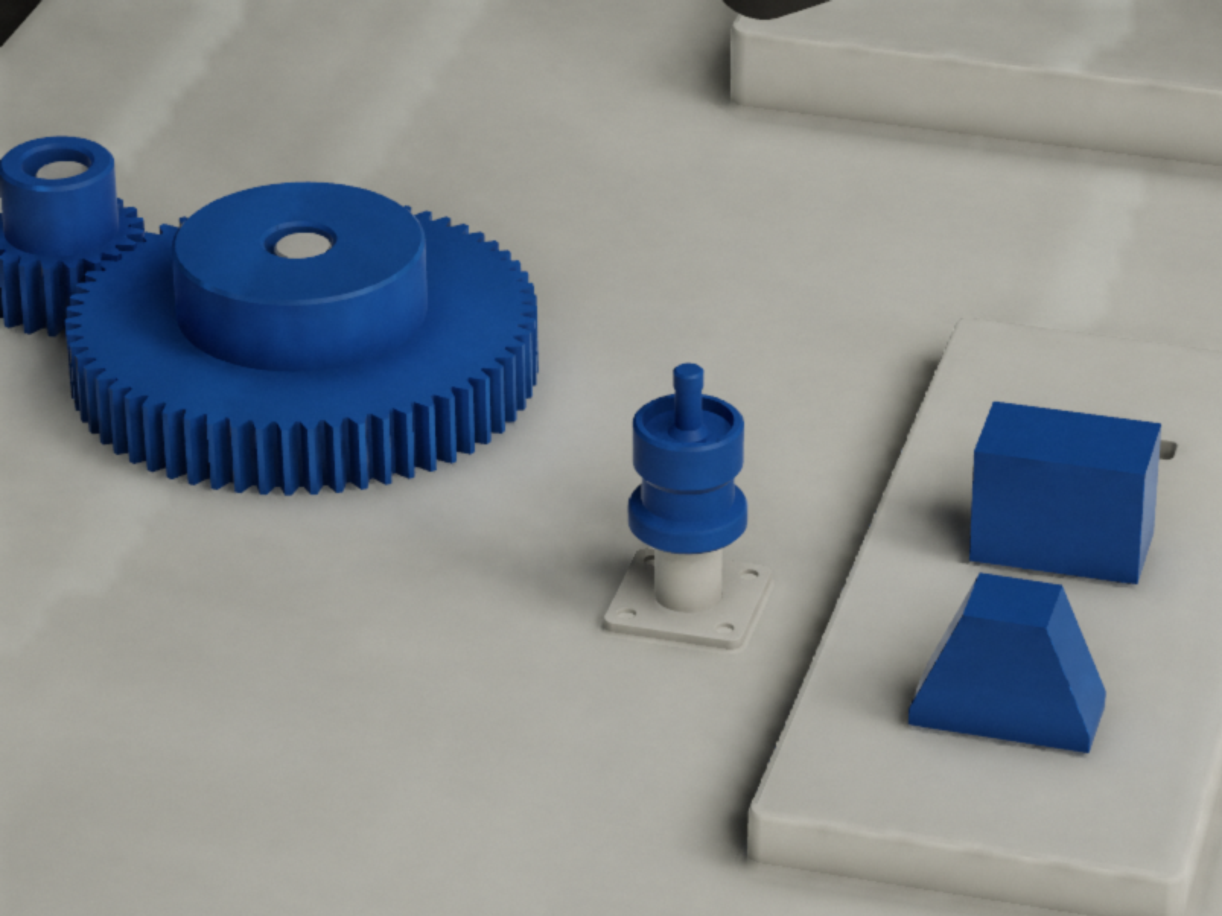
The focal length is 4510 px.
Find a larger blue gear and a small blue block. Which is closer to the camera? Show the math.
Larger blue gear: at (445, 368), depth ≈ 58.7 cm
Small blue block: at (992, 667), depth ≈ 51.6 cm
Comparison: 51.6 < 58.7
Closer to the camera: small blue block
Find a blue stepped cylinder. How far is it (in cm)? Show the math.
Pixel: (670, 516)
Edge pixels: (687, 362), (687, 553)
Size in pixels = 553 - 362 = 191 px
True size ≈ 2.3 cm
Depth = focal length * true size / size in pixels = 4510 * 2.3 / 191 = 54.3 cm
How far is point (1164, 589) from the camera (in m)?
0.549
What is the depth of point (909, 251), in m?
0.636
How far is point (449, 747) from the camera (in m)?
0.533
